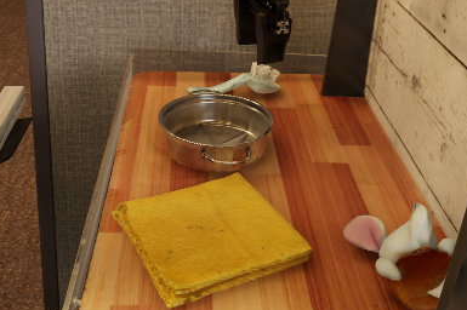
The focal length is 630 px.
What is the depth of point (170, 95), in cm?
63.7
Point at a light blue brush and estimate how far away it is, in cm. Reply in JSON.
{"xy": [261, 81], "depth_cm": 63.6}
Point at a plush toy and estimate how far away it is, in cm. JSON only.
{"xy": [427, 259], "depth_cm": 37.6}
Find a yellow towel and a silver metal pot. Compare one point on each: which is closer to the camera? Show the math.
Yellow towel: pixel (194, 236), depth ~ 41.0 cm
Silver metal pot: pixel (205, 142), depth ~ 54.8 cm
Compare the depths: 41.0 < 54.8
Closer: yellow towel
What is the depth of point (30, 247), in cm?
120.7
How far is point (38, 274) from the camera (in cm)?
114.0
